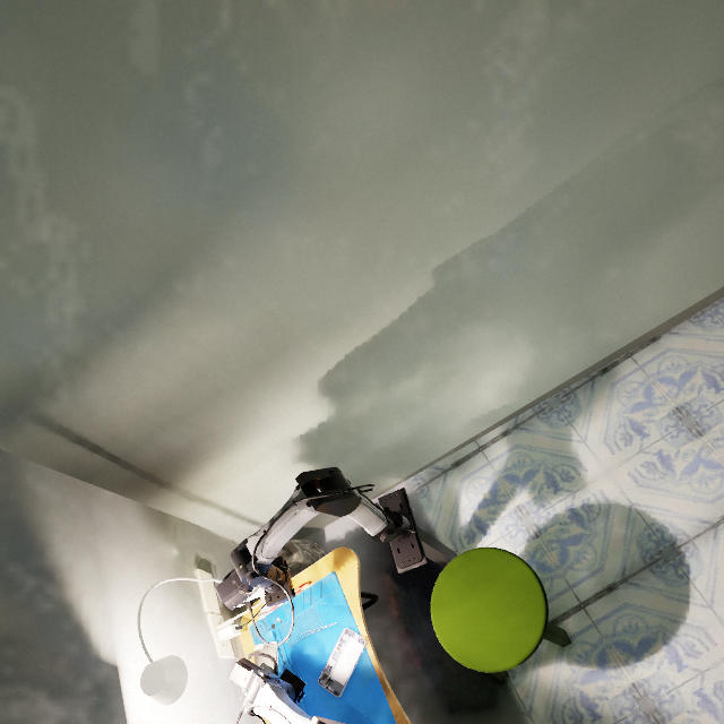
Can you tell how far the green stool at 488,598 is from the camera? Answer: Depth: 180cm.
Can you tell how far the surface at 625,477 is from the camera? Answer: Depth: 212cm.
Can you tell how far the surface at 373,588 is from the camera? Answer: Depth: 226cm.
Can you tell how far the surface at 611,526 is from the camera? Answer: Depth: 207cm.
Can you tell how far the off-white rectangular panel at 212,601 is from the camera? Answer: Depth: 187cm.
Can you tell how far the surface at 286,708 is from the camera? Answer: Depth: 139cm.
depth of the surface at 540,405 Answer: The depth is 232cm.
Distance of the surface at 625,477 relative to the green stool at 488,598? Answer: ~63cm
